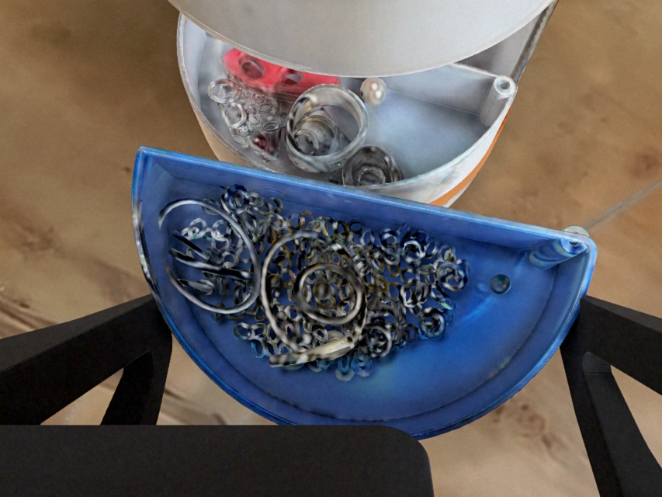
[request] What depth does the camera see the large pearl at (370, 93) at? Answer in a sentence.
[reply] From where the picture was taken, the large pearl at (370, 93) is about 21.0 centimetres away.
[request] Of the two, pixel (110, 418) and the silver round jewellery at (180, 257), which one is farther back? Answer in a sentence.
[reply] Of pixel (110, 418) and the silver round jewellery at (180, 257), the camera is farther from the silver round jewellery at (180, 257).
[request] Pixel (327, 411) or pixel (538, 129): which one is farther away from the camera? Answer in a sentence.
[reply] Of pixel (327, 411) and pixel (538, 129), the one sitting further away is pixel (538, 129).
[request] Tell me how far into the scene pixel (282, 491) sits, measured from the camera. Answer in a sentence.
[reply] Measured from the camera, pixel (282, 491) is 6.5 centimetres away.
